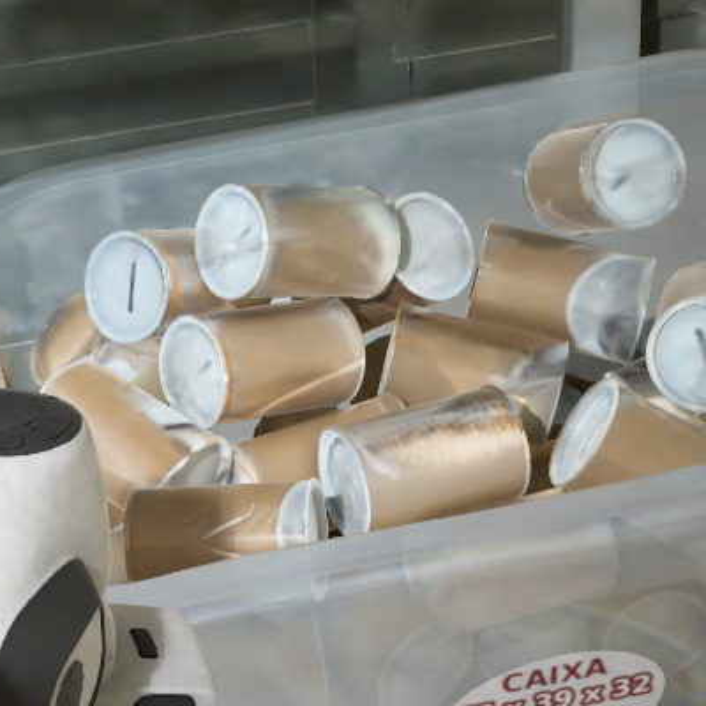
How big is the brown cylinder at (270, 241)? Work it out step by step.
Real size ≈ 11.7 cm
Edges: (194, 241), (400, 241)
Size in the image = 400 - 194 = 206 px
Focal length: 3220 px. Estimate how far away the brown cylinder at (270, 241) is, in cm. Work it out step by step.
Depth = focal length · real size / size in the image = 3220 · 11.7 / 206 = 182.9 cm
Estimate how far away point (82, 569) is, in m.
1.39
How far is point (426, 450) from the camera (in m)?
1.72
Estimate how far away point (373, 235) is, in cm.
181.5
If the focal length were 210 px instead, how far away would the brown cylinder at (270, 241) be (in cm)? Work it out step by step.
Depth = focal length · real size / size in the image = 210 · 11.7 / 206 = 11.9 cm
